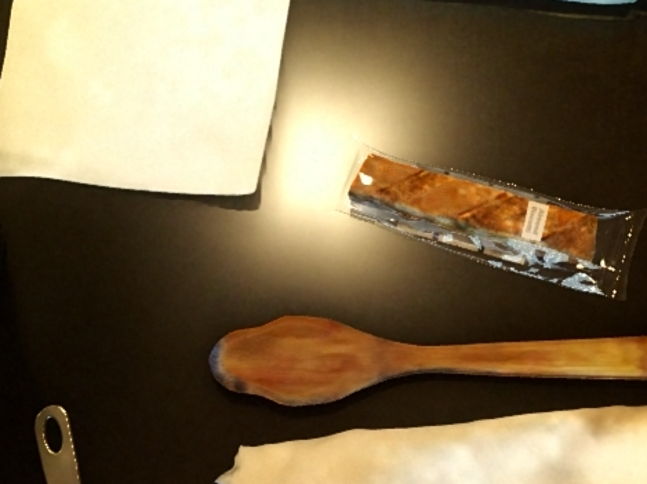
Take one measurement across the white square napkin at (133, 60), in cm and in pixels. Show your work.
Real size ≈ 16.3 cm
Edges: (7, 41), (277, 83)
Apparent size = √((277 - 7)² + (83 - 41)²) = 273 px
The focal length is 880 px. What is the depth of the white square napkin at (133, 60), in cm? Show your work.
Depth = focal length × real size / apparent size = 880 × 16.3 / 273 = 52.5 cm
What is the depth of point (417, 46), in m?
0.496
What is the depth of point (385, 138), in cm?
48.2
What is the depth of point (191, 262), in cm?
47.3
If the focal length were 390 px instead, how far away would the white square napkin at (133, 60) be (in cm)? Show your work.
Depth = focal length × real size / apparent size = 390 × 16.3 / 273 = 23.3 cm
